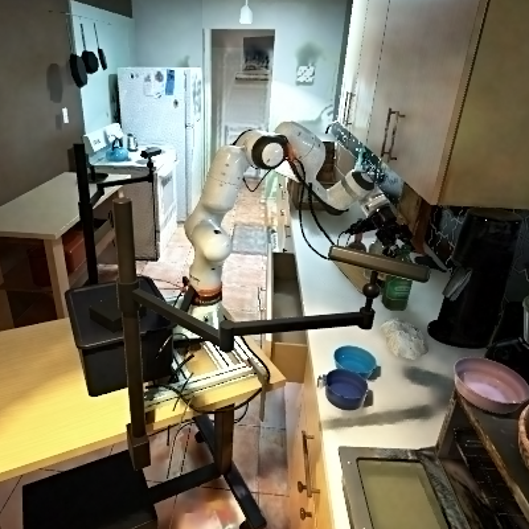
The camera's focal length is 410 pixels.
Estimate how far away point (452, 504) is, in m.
0.750
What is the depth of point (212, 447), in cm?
189.2
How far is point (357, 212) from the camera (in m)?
2.424
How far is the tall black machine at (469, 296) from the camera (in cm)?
123.8
